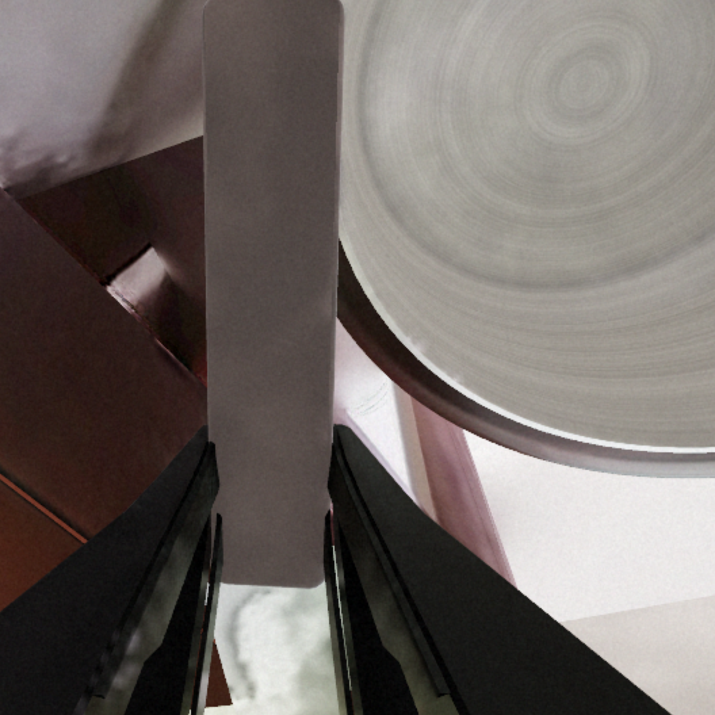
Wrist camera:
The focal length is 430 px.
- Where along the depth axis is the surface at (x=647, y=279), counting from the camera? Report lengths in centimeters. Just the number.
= 42.6
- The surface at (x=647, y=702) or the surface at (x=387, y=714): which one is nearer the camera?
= surface at (x=647, y=702)
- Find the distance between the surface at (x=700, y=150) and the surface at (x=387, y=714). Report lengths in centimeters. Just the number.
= 45.2
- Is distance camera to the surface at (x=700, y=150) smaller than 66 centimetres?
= Yes
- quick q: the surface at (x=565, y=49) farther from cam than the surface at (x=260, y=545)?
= Yes
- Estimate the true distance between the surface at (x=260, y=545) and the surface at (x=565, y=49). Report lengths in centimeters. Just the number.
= 39.7
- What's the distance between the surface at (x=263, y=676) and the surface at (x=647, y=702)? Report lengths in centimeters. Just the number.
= 9.0
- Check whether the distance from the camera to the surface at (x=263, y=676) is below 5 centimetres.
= No
